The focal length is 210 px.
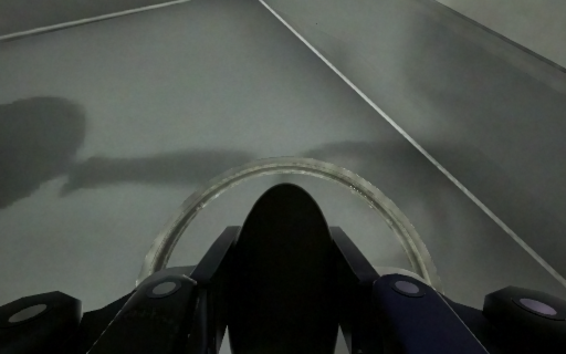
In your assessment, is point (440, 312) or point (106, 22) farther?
point (106, 22)

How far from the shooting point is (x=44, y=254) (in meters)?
0.171

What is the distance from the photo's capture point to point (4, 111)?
0.812 ft

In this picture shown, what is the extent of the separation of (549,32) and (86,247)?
1.202ft

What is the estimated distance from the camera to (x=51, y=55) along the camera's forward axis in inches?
11.82

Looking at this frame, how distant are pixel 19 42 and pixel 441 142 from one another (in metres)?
0.594

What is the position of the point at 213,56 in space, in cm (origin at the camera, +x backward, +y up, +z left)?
(-30.3, 17.6, 10.1)

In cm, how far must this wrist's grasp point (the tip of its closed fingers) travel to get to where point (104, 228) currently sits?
18.5

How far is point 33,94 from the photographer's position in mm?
261

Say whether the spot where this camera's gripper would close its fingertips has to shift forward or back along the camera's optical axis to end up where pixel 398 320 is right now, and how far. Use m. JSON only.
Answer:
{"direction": "back", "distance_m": 0.054}

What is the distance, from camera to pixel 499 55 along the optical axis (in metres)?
0.144

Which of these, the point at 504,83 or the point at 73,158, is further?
the point at 73,158

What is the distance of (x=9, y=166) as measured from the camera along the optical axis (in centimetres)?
21.1

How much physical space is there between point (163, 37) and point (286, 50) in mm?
198

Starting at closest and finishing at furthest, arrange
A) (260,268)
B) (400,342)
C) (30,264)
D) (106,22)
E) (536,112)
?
(400,342) < (260,268) < (536,112) < (30,264) < (106,22)

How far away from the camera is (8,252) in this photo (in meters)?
0.172

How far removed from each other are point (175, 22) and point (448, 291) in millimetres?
502

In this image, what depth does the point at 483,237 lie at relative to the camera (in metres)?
0.182

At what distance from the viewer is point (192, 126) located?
239mm

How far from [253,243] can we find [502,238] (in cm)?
23.4

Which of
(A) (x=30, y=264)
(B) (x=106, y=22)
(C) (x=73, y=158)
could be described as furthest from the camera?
(B) (x=106, y=22)

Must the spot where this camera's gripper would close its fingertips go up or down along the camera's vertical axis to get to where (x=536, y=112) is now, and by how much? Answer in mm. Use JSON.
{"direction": "up", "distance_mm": 74}

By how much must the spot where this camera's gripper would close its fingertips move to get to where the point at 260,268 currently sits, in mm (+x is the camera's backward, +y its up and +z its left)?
(24, 3, 7)

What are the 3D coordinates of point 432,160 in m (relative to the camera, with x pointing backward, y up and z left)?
(-0.218, 0.017, -0.158)

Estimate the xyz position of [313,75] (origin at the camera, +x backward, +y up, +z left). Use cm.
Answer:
(-28.5, 13.9, -4.2)

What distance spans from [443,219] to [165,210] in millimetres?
255

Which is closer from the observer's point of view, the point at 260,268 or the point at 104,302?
the point at 260,268
